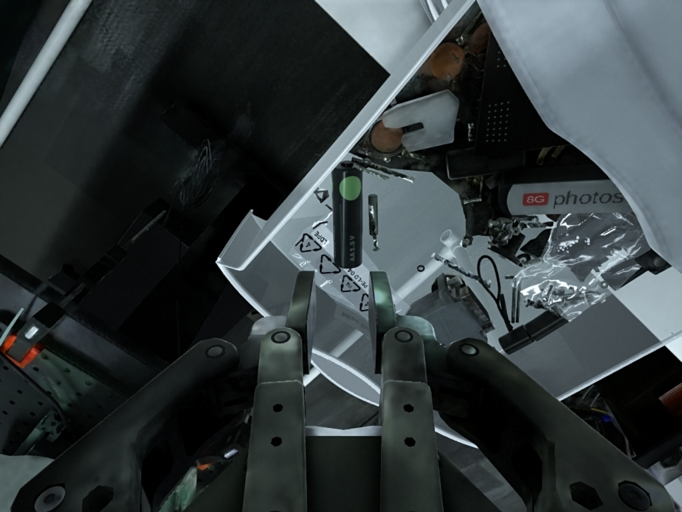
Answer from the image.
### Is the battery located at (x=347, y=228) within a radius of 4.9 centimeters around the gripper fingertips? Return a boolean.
true

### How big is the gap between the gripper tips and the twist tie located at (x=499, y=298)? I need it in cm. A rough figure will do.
approx. 9 centimeters

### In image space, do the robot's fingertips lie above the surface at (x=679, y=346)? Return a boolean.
true

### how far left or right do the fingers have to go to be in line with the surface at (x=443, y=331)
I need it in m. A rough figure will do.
right by 0.05 meters

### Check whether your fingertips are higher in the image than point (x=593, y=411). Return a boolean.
true

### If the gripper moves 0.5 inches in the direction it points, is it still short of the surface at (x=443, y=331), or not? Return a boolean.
true

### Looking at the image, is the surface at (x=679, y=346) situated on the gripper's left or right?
right

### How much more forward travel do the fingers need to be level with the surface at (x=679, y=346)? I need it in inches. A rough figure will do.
approx. 5 inches

